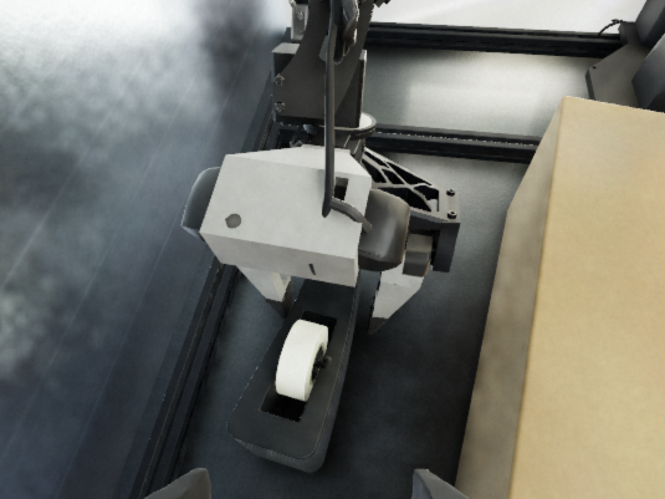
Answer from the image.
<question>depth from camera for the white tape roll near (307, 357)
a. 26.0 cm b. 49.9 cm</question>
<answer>a. 26.0 cm</answer>
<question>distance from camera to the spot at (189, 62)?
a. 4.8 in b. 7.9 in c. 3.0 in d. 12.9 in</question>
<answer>d. 12.9 in</answer>
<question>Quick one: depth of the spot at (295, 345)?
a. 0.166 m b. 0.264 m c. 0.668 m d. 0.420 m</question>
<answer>b. 0.264 m</answer>
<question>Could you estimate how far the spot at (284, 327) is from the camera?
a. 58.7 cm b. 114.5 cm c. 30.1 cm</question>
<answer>c. 30.1 cm</answer>
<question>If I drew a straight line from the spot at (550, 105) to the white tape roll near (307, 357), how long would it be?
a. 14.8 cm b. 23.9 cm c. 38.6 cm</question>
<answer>c. 38.6 cm</answer>
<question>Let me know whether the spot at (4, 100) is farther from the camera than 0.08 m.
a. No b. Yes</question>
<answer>b. Yes</answer>
